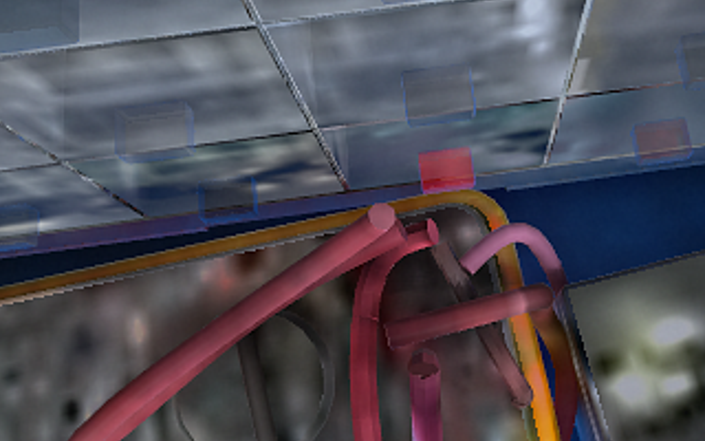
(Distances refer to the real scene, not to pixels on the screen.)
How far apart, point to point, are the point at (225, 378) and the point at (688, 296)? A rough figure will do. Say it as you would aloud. twelve centimetres
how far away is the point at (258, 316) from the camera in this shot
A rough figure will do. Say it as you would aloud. nineteen centimetres
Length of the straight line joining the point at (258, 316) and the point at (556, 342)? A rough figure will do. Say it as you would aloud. eight centimetres
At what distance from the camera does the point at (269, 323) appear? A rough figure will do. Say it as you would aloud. twenty-one centimetres
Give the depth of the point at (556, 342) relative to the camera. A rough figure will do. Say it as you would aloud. twenty-one centimetres
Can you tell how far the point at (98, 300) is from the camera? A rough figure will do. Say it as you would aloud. twenty-two centimetres
